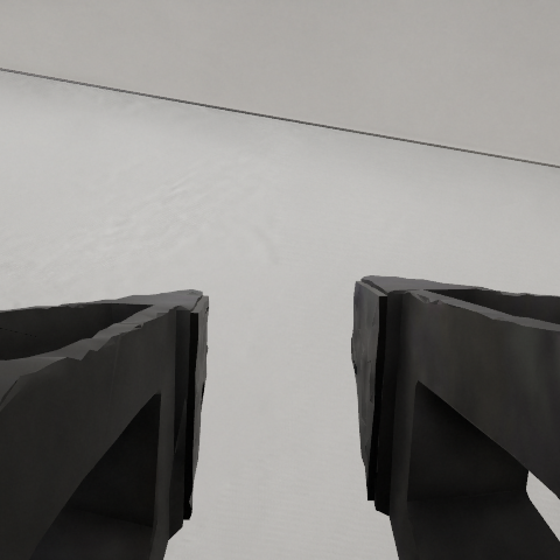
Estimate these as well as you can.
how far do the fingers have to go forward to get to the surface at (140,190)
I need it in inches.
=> 13.7 inches in the pointing direction.
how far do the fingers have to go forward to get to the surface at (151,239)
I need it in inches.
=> 12.6 inches in the pointing direction.
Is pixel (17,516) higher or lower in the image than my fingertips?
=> In the image, pixel (17,516) appears lower than the fingertips.
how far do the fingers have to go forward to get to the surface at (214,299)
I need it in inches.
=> 11.5 inches in the pointing direction.
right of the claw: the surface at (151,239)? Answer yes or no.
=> no
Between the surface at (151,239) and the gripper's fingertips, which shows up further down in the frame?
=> The gripper's fingertips are further down in the frame.
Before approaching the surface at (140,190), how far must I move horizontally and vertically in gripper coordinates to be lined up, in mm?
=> The gripper should go 75 millimetres left and 77 millimetres down.
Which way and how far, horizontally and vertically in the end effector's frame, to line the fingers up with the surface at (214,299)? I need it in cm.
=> Move 3.1 centimetres left and 12.1 centimetres down.
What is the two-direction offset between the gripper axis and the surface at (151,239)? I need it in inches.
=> It's 2.6 inches left and 3.8 inches down.
